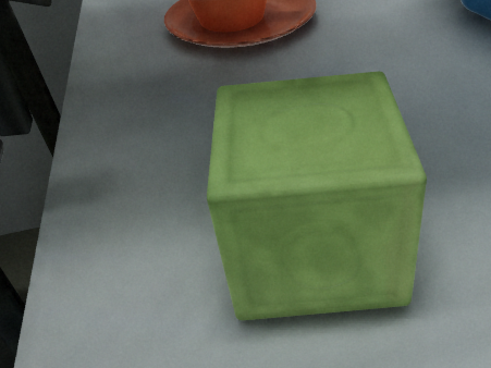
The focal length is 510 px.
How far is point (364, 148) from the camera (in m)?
0.137
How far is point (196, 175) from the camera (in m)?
0.217
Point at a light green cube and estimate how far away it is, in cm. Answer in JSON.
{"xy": [298, 225], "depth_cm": 13.5}
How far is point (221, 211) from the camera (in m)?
0.129
